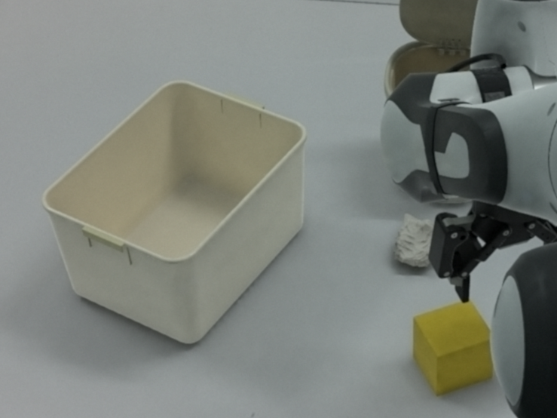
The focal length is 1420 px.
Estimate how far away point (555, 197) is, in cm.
86.0
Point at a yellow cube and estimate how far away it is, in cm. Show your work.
Position in the image: (454, 330)
Edges: (439, 307), (466, 387)
Size in pixels = √((466 − 439)² + (387 − 307)²) = 84 px
Actual size ≈ 8.3 cm
Depth = focal length × actual size / size in pixels = 1420 × 8.3 / 84 = 140.3 cm
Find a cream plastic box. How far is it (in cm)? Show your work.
Position in the image: (202, 234)
Edges: (91, 300), (264, 108)
Size in pixels = √((264 − 91)² + (300 − 108)²) = 258 px
Actual size ≈ 27.4 cm
Depth = focal length × actual size / size in pixels = 1420 × 27.4 / 258 = 150.8 cm
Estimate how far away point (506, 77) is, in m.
1.067
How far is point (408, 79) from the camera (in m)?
1.079
